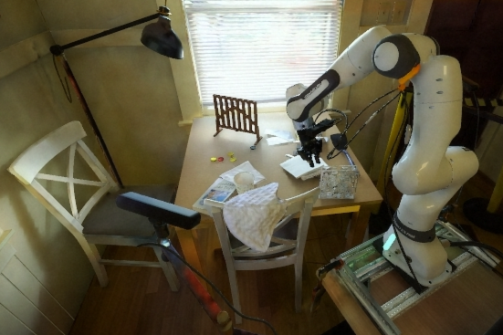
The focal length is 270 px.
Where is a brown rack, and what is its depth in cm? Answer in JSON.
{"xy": [256, 109], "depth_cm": 146.1}
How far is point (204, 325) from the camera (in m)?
1.464
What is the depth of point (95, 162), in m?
1.514
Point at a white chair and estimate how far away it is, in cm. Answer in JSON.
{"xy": [286, 235], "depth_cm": 133.0}
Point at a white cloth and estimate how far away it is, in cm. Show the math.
Position in the image: (255, 216)
Opposite edges: (231, 233), (287, 206)
Size in pixels = sqrt((287 - 231)^2 + (233 - 206)^2) = 62 px
True size: about 21.6 cm
Distance = focal length * true size / size in pixels = 270 * 21.6 / 62 = 94.1 cm
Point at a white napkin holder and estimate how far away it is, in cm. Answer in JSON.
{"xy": [340, 195], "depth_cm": 119.1}
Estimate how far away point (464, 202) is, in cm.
223.1
